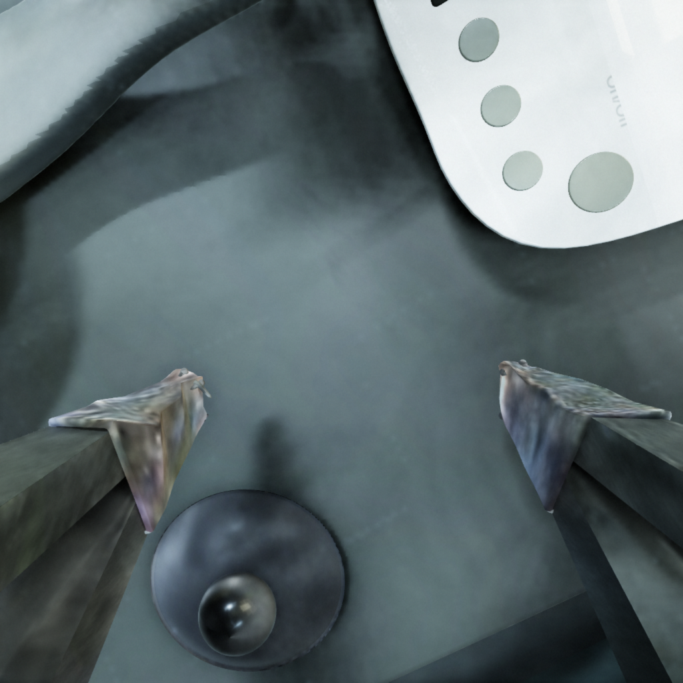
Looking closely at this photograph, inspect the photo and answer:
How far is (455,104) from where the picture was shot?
99mm

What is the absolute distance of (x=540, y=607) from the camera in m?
0.138

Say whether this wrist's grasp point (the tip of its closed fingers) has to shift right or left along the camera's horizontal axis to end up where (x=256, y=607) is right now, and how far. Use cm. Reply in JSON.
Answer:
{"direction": "left", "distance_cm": 2.4}

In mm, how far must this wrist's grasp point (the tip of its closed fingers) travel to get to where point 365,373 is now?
32

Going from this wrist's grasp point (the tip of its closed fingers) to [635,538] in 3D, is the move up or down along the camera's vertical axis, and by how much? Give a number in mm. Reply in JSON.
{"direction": "down", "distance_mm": 22}

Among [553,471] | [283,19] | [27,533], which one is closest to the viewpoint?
[27,533]

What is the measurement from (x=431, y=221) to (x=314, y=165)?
37 millimetres

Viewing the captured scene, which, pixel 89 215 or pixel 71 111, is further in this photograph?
pixel 89 215

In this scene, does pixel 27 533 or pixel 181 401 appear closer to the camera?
pixel 27 533

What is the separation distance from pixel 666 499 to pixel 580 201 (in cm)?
6.6

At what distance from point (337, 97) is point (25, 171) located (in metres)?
0.082

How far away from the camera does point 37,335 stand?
0.425 ft

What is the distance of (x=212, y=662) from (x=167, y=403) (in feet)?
0.339

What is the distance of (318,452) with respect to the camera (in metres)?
0.134

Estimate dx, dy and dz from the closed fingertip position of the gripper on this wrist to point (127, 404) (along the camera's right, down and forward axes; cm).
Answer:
(-4.2, 0.2, -1.9)

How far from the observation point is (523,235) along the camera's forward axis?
10.1 cm

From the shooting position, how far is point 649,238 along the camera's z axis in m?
0.127

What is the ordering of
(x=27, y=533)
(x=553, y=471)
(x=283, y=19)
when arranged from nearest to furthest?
(x=27, y=533), (x=553, y=471), (x=283, y=19)

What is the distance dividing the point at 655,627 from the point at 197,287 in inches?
4.81

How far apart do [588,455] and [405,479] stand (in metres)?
0.072

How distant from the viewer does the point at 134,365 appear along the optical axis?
13.1 cm

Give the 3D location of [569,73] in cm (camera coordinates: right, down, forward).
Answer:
(4.8, -5.6, 9.2)

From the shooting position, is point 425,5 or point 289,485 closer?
point 425,5

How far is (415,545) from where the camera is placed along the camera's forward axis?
0.137m

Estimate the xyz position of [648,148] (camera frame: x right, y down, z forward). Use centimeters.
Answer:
(6.4, -4.0, 9.1)

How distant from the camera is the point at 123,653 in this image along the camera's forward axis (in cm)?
14.1

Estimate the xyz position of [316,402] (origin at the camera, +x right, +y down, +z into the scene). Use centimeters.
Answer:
(-0.8, 1.8, 13.2)
